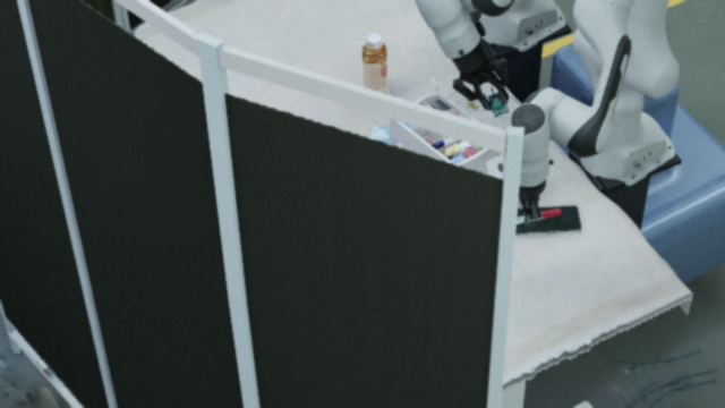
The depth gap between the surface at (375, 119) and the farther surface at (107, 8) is 2.9 feet.
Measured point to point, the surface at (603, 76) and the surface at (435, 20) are 1.5 feet apart.
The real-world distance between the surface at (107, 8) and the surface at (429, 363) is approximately 7.4 feet.
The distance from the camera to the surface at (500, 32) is 13.8 feet.
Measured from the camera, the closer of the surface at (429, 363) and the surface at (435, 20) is the surface at (429, 363).
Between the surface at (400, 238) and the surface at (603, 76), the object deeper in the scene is the surface at (603, 76).
